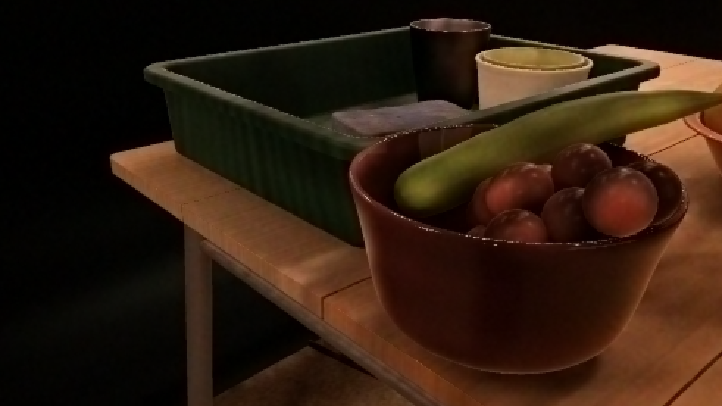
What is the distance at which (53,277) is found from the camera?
2.368 ft

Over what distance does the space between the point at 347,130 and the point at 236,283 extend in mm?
464

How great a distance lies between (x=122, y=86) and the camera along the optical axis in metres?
0.719

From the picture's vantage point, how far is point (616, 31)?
151.4cm

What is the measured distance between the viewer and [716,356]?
0.296 meters

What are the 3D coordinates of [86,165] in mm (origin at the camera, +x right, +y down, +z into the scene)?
(-299, -41, 714)

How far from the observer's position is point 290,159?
15.98 inches

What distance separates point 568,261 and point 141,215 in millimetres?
645

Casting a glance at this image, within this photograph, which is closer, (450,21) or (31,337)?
(450,21)

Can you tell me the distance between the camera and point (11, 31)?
0.627 metres

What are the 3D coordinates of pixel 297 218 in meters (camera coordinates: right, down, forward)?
(-0.041, 0.010, 0.429)

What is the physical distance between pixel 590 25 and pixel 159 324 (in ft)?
3.582

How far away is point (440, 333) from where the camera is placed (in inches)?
10.23

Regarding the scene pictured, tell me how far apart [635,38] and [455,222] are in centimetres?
144.4

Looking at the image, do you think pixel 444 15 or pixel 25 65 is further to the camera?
pixel 444 15

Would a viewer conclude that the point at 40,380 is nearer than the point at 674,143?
No

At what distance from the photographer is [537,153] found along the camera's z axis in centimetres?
30.5
